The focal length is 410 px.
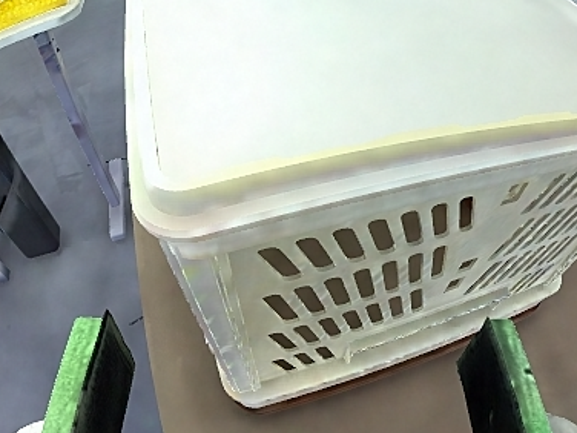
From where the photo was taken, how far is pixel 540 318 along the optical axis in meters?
0.285

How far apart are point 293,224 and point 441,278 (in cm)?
10.9

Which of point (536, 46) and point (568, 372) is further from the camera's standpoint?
point (568, 372)

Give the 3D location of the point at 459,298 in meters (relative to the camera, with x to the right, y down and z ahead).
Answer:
(0.097, 0.045, 0.213)

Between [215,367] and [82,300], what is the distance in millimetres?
1190

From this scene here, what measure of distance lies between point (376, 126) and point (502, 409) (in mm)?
70

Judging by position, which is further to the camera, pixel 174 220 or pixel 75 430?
pixel 174 220

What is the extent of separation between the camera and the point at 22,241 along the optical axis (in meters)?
1.243

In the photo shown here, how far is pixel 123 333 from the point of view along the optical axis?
1.177 meters

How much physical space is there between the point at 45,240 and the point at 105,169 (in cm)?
33.6

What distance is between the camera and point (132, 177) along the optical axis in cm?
9.7

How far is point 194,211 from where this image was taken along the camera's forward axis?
88 mm

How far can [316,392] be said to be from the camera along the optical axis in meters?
0.243

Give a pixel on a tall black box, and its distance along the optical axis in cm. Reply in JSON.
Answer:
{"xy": [6, 206], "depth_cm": 110.5}

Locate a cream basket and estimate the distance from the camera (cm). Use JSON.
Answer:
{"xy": [264, 16], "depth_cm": 13.5}

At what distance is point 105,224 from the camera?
4.725ft

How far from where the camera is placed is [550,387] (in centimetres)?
24.9

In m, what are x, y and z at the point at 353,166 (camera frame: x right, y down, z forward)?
(0.015, -0.012, 0.093)

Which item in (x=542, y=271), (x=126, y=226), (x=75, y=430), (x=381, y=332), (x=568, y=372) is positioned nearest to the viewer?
(x=75, y=430)
